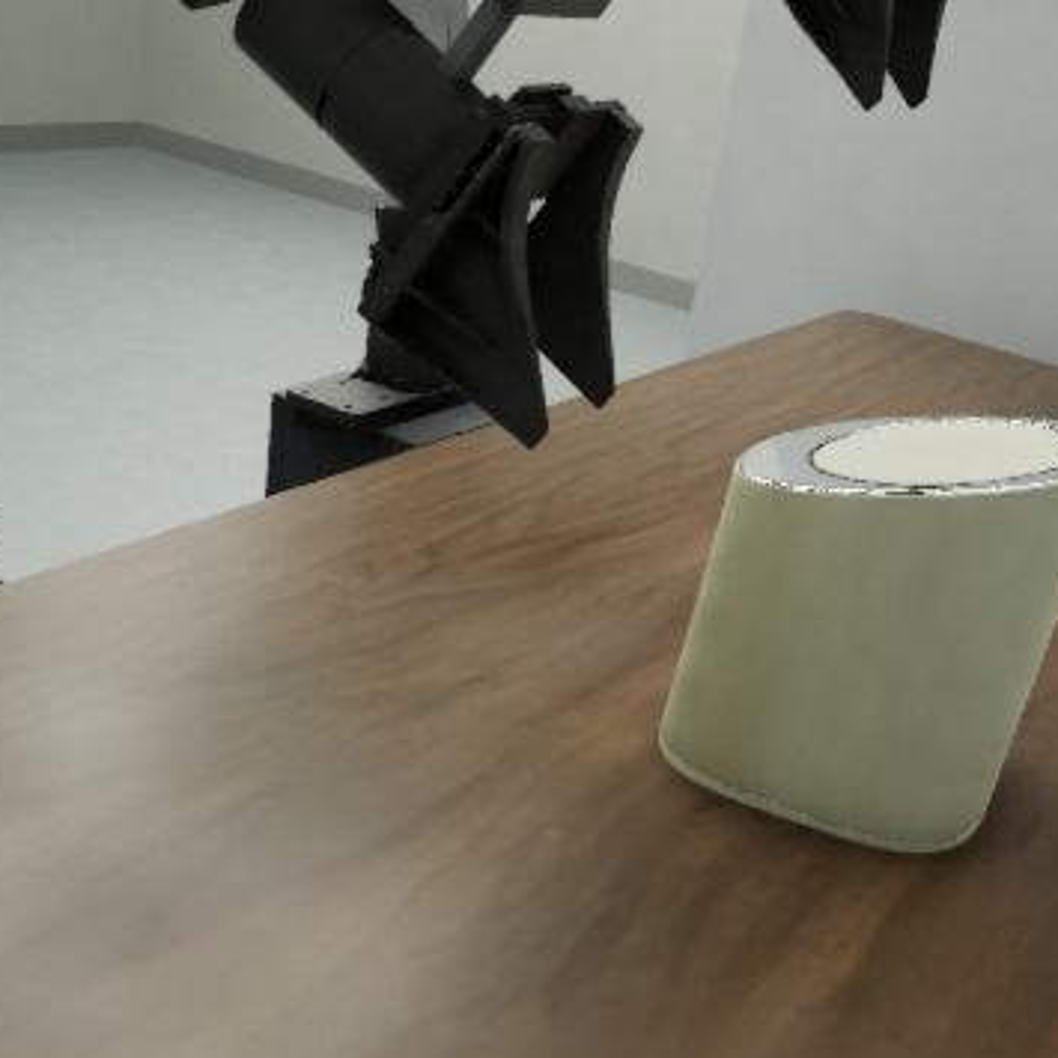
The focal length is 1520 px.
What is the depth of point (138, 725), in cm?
57.3
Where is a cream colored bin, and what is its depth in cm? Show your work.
Position in the image: (803, 651)
Opposite edges: (812, 816), (945, 417)
Size in the image = √((945 − 812)² + (816 − 417)²) = 421 px
Physical size ≈ 17.1 cm
Depth = focal length × physical size / size in the image = 1520 × 17.1 / 421 = 61.7 cm
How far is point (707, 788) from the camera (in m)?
0.600
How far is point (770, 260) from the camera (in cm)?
149.1
